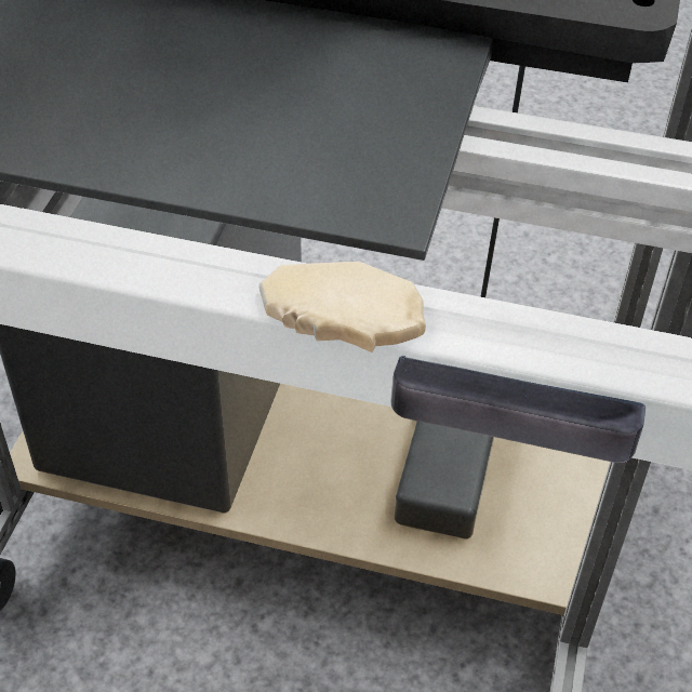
estimated depth of the point at (104, 115) - 0.294 meters
estimated depth of the point at (465, 617) - 0.926 meters
estimated depth of the point at (437, 376) - 0.242 meters
estimated depth of the point at (78, 29) - 0.320 meters
